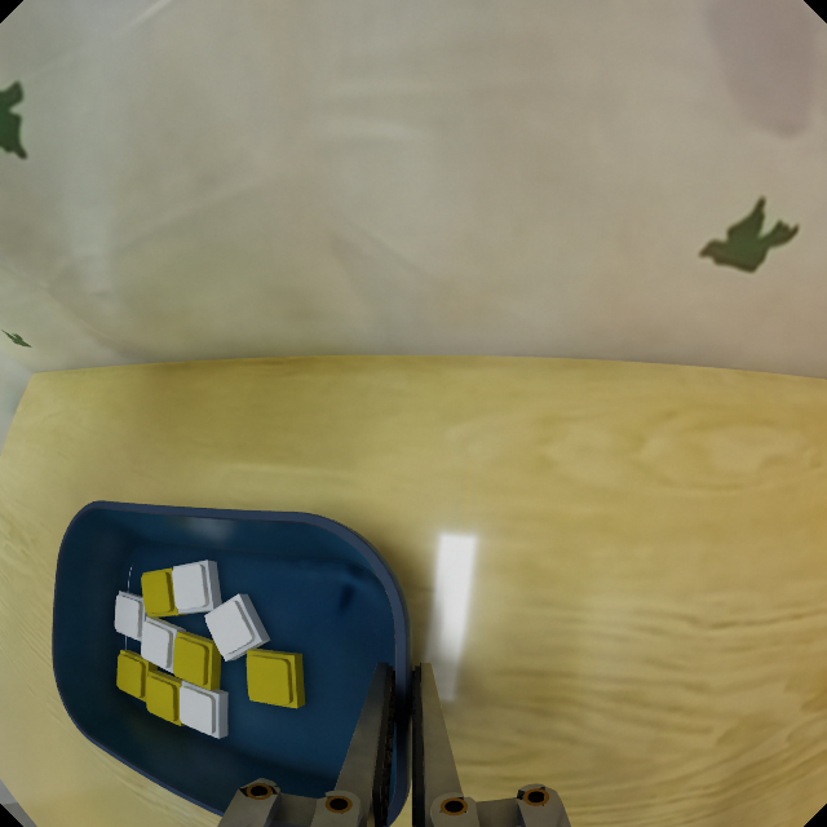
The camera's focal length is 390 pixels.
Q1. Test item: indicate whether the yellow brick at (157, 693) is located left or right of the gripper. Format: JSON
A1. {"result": "left"}

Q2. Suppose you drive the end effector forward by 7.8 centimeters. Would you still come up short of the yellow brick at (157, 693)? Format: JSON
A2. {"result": false}

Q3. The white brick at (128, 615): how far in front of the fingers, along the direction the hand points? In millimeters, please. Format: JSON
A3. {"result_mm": 64}

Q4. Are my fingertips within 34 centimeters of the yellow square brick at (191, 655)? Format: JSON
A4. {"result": true}

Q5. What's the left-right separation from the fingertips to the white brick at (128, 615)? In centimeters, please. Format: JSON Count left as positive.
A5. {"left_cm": 19.1}

